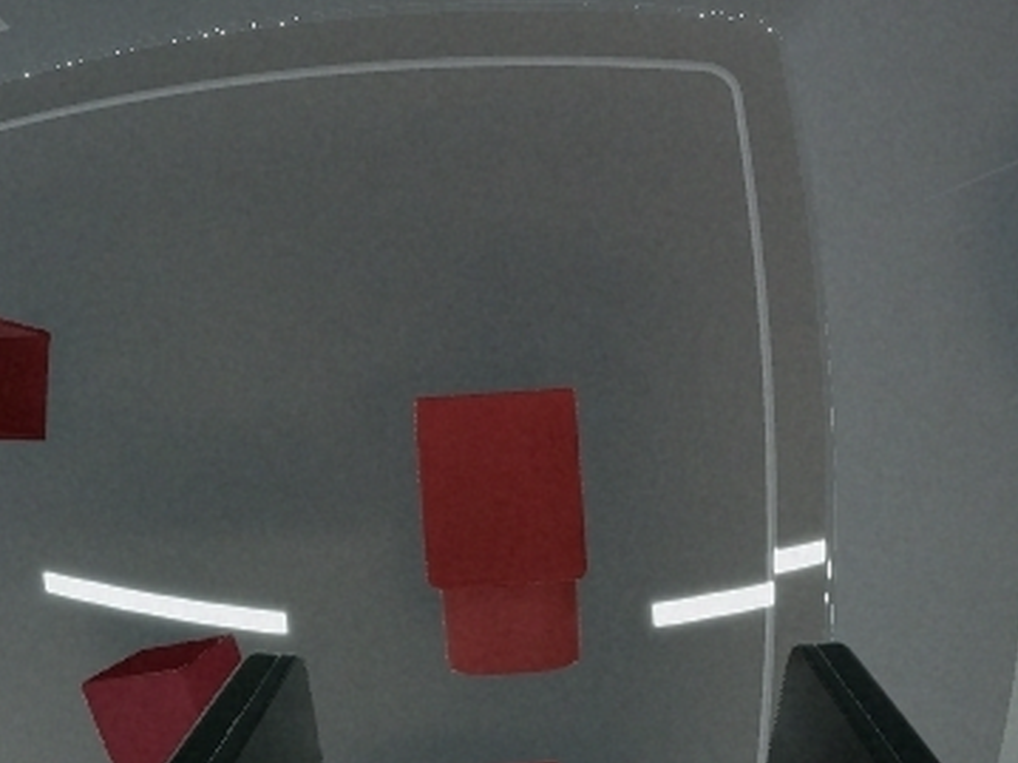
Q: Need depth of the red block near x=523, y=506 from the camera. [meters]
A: I'd say 0.125m.
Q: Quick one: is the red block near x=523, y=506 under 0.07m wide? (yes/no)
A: Yes.
